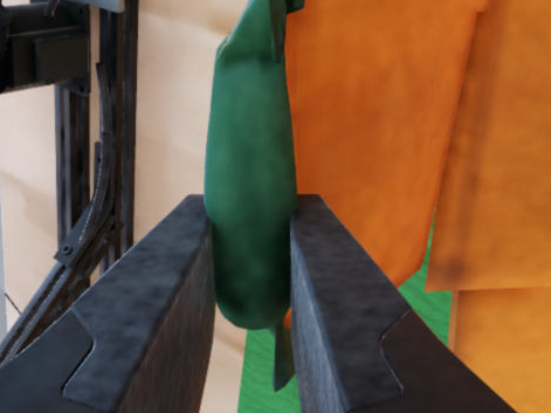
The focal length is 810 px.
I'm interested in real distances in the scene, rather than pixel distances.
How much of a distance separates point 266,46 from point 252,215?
0.02 m

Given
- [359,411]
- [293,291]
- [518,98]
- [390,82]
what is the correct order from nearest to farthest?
1. [359,411]
2. [293,291]
3. [390,82]
4. [518,98]

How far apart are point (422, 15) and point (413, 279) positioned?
255mm

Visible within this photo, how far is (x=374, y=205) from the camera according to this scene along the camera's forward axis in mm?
159

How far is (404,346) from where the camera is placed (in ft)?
0.27

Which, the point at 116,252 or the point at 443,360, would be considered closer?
the point at 443,360

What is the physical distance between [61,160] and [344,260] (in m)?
0.59

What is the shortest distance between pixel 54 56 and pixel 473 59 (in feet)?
1.37

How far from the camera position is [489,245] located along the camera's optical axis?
19.0cm

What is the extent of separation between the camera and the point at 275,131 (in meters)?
0.11

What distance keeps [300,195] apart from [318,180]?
27 millimetres

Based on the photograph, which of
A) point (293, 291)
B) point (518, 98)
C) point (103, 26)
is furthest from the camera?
point (103, 26)

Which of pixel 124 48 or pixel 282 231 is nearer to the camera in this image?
pixel 282 231

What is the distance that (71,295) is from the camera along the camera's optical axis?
0.62 meters

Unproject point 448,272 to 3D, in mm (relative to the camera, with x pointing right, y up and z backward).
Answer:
(41, -16, -192)

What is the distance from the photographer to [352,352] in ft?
0.26

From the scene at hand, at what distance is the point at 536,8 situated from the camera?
16.7 cm

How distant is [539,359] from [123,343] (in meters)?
0.16

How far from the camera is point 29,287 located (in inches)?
30.95

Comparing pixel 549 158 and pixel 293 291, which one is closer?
pixel 293 291

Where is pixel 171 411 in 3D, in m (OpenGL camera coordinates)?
(-0.012, -0.024, -0.094)

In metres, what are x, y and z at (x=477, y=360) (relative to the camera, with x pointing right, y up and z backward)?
(0.053, -0.040, -0.211)

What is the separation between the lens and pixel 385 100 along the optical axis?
0.481 feet
